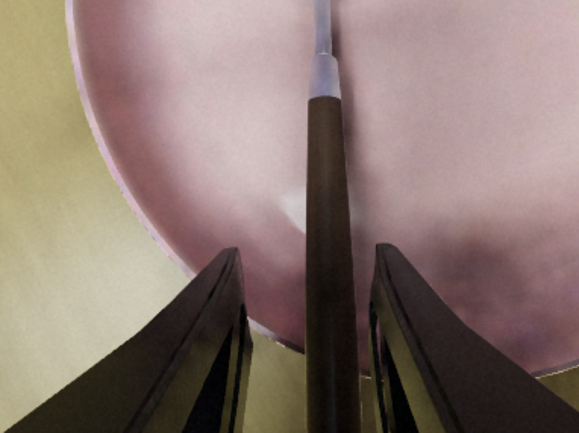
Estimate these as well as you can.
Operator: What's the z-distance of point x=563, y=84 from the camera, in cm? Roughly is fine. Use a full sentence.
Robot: The distance between the lens and point x=563, y=84 is 14 centimetres.
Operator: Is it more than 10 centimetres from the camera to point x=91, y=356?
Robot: Yes.
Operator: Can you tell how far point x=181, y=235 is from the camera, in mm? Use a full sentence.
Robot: From where the picture was taken, point x=181, y=235 is about 135 millimetres away.
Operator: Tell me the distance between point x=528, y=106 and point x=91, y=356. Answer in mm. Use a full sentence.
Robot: A straight line from point x=528, y=106 to point x=91, y=356 would be 166 millimetres long.
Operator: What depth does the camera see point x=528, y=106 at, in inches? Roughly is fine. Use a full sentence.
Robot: Point x=528, y=106 lies at roughly 6 inches from the camera.
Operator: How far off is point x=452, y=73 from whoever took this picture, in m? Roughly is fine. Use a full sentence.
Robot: From where the picture was taken, point x=452, y=73 is about 0.14 metres away.
